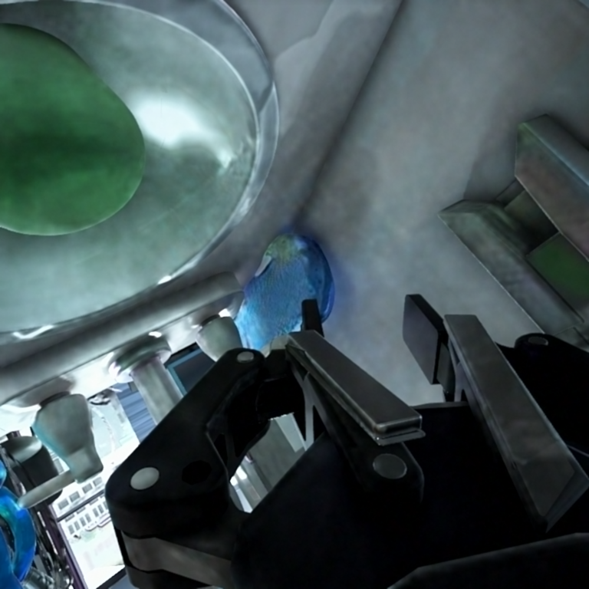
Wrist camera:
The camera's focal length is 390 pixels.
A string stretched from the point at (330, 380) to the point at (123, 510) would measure 4.8 centimetres.
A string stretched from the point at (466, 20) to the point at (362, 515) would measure 15.7 centimetres.
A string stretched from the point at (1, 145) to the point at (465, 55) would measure 15.6 centimetres.
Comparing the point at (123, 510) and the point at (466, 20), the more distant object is the point at (466, 20).
